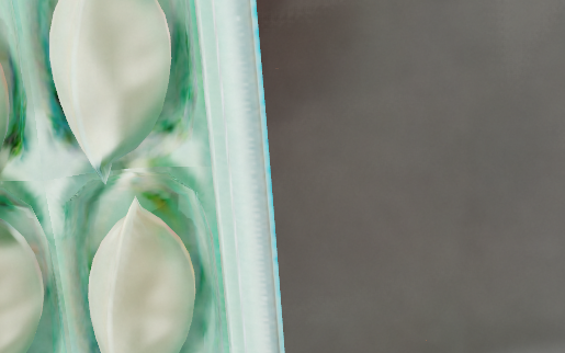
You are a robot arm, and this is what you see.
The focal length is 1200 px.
Looking through the camera, pixel <26, 16> is about 25 centimetres away.
Seen from the camera, pixel <161, 98> lies at a depth of 25 centimetres.
The estimated depth of pixel <275, 349> from the camera is 26 centimetres.
The camera sees pixel <133, 167> at a depth of 26 centimetres.
